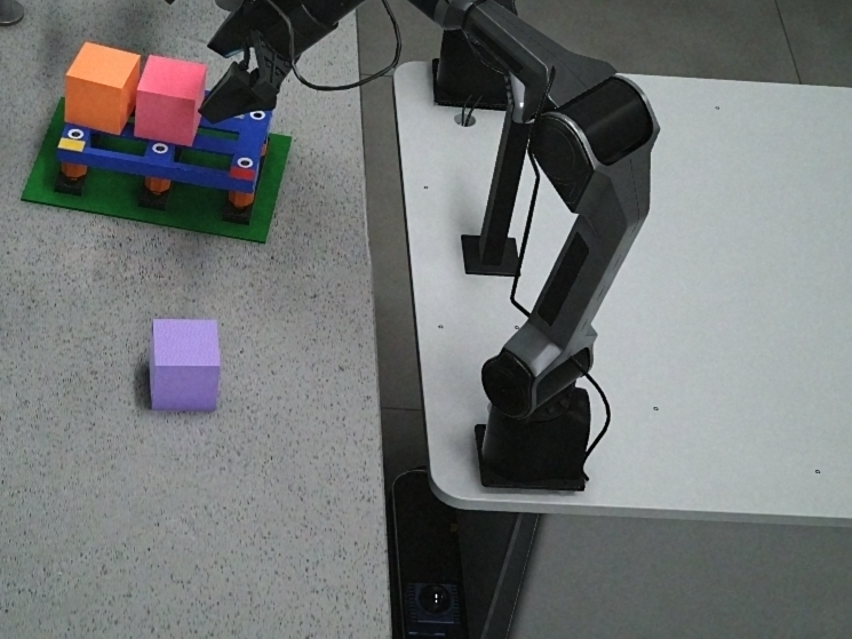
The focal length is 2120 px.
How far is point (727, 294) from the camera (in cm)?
226.3
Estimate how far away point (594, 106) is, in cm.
175.9
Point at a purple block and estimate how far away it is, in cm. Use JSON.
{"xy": [196, 354], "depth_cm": 190.5}
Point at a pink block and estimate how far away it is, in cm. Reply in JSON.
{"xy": [160, 106], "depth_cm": 209.2}
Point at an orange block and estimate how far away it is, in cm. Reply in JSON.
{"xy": [114, 77], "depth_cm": 209.5}
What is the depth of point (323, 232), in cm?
213.3
